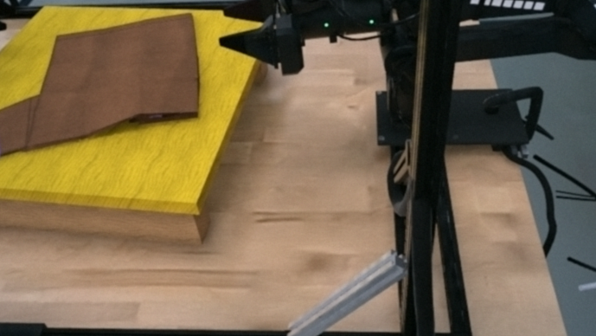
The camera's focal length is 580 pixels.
Measure the straight-line distance from the shirt seen at column 138, row 86 to the board seen at column 169, row 158. I need it in centimeters. Answer: The shirt seen at column 138, row 86 and the board seen at column 169, row 158 sit about 13.4 cm from each other.
Could you check which is nearer to the camera, the shirt seen at column 138, row 86 or the spot at pixel column 245, row 313? Answer: Measured from the camera, the closer of the shirt seen at column 138, row 86 and the spot at pixel column 245, row 313 is the spot at pixel column 245, row 313.
What's the z-distance of the board seen at column 169, row 158 from the camera, in centimeters? Answer: The board seen at column 169, row 158 has a depth from the camera of 72.7 cm.
what is distance between the spot at pixel column 55, row 104 and the spot at pixel column 245, row 313
I need it in centimeters. Answer: Measured in 3D, the distance from the spot at pixel column 55, row 104 to the spot at pixel column 245, row 313 is 39.5 cm.
What's the distance from my viewpoint to the spot at pixel column 486, row 133, in centimeters? Answer: The spot at pixel column 486, row 133 appears at a camera distance of 82.8 cm.
